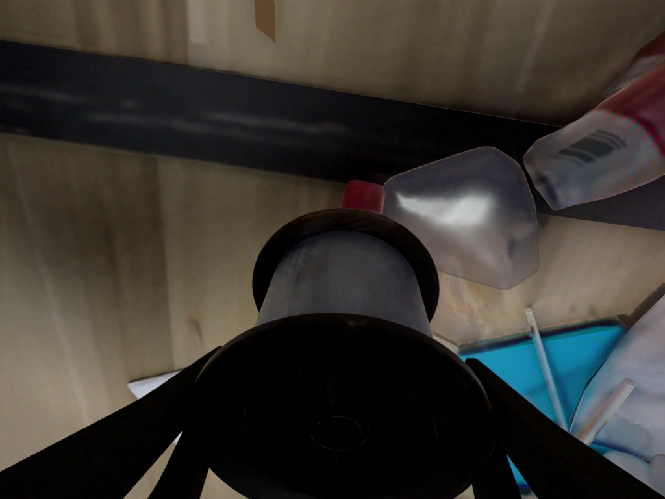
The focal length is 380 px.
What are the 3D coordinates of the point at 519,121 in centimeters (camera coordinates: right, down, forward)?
(9.5, -6.5, 19.1)

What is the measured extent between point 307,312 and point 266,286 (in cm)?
5.3

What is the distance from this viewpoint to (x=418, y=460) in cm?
9.2

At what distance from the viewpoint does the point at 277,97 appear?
19.4 cm

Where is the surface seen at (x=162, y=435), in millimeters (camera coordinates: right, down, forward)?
(-34, 37, 75)

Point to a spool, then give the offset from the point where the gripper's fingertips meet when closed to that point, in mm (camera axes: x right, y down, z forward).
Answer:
(305, 422), offset (-10, 8, -16)

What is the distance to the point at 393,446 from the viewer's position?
0.102 metres

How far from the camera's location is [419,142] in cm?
19.9

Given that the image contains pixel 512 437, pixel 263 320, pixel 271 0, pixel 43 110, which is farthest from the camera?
pixel 43 110

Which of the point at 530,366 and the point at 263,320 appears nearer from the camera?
the point at 263,320

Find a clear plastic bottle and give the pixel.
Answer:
[472, 223]

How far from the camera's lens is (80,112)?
0.676ft

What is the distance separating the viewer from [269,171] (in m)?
0.212

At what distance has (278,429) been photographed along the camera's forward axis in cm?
9.7

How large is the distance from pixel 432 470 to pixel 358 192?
132 millimetres

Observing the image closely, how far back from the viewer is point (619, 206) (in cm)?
20.7

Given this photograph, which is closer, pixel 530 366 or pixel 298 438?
pixel 298 438

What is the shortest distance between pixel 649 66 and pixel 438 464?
0.549 ft

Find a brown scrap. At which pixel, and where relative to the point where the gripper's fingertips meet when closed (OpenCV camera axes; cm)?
[267, 22], offset (-3.4, -14.3, 6.8)
